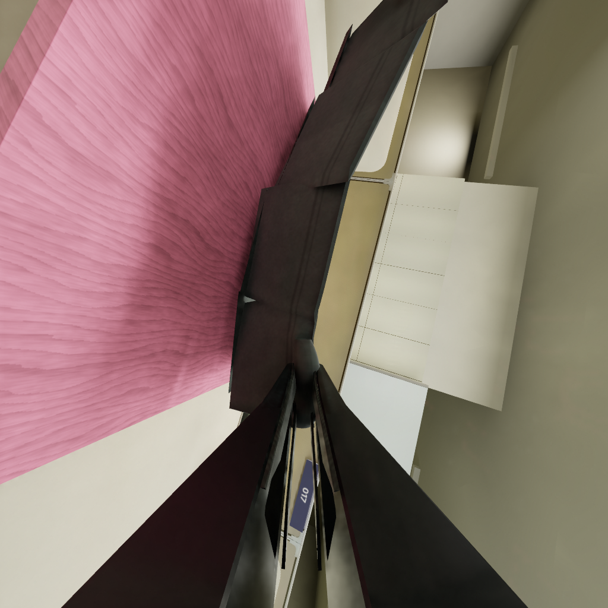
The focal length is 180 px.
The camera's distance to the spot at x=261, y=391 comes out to 11.7 cm.
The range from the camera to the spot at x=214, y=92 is 10.3 cm.
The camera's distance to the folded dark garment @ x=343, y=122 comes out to 10.4 cm.
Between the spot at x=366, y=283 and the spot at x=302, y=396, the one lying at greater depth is the spot at x=366, y=283.
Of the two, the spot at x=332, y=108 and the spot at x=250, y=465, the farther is the spot at x=332, y=108.
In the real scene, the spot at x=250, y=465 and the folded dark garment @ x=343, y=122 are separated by 15.9 cm, point to point.
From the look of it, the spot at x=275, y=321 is 12.2 cm from the camera.
